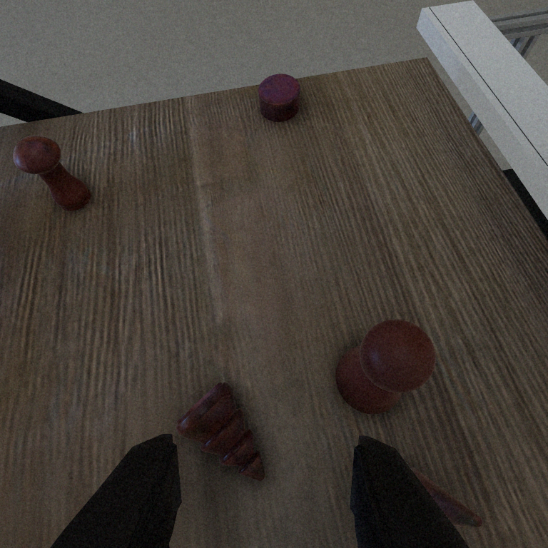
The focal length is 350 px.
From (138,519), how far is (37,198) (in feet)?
0.92

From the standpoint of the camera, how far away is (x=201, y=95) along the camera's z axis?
1.058 ft

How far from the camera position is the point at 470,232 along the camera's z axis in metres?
0.24

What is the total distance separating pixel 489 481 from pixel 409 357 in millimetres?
102

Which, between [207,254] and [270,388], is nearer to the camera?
[270,388]

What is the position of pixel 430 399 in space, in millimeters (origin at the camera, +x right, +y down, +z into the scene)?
(89, 72, 197)

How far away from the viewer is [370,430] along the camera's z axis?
0.626 feet

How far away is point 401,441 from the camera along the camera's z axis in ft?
0.62

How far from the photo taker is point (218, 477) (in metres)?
0.18

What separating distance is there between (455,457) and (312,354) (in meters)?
0.09

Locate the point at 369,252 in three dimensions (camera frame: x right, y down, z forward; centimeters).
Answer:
(6.7, -1.5, 24.1)

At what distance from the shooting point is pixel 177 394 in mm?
204

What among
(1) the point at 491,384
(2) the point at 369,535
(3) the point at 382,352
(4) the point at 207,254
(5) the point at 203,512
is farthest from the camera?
(4) the point at 207,254

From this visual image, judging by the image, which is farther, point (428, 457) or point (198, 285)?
point (198, 285)

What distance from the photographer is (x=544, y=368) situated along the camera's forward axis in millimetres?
202

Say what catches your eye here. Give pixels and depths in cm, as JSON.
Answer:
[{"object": "large red pawn", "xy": [394, 371], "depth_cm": 13.8}, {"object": "small red pawn", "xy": [28, 159], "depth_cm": 22.1}, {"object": "purple red short cylinder", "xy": [277, 103], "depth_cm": 28.7}, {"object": "dark red ridged cone", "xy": [216, 429], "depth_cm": 17.0}]

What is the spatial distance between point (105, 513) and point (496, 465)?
0.19 m

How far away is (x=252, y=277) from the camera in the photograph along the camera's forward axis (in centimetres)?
23.6
